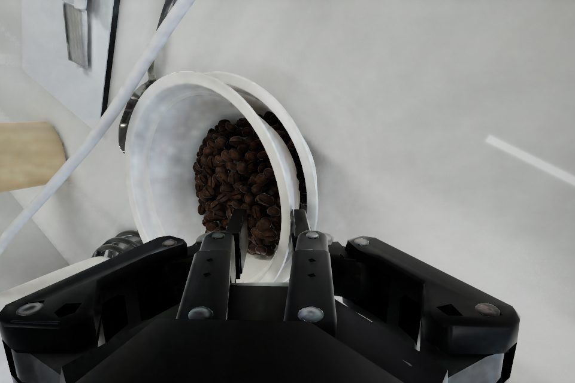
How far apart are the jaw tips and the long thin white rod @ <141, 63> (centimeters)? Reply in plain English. The gap between the jaw tips and the long thin white rod @ <141, 63> is about 13.2 cm.
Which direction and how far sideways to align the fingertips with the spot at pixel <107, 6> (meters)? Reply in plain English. The lateral offset of the spot at pixel <107, 6> from the gripper fingertips is 0.166 m to the left.
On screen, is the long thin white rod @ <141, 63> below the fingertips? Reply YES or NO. NO.
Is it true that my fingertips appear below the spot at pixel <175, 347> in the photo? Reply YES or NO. NO.
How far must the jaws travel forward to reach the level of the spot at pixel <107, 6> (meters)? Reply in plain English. Along where the gripper points, the separation between its tips and the spot at pixel <107, 6> is 0.200 m.
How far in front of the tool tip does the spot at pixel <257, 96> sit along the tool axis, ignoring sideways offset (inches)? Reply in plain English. The fingertips would draw even with the spot at pixel <257, 96> after a forward move of 1.3 in.
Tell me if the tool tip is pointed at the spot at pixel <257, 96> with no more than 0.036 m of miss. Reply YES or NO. NO
